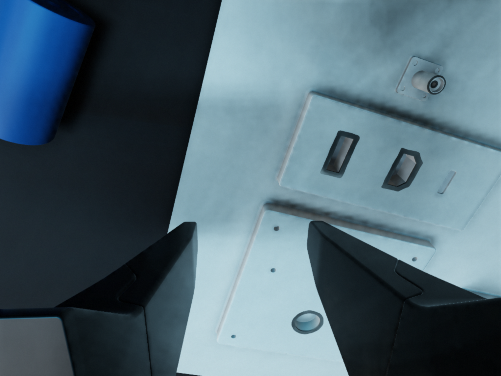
(1) Am I, at my fingertips, closer than 2 inches to the surface at (323,125)?
Solution: nope
(2) how far to the surface at (29,4) from the fingertips
Reply in plain English.
Solution: It measures 4.5 inches.
(3) I'm aiming for the surface at (93,222): left or right from here? Reply in plain English.
Solution: I'd say left.
(4) How much approach distance remains between the fingertips and the surface at (93,222)? Reply in plain English.
Solution: 3.4 inches ahead.
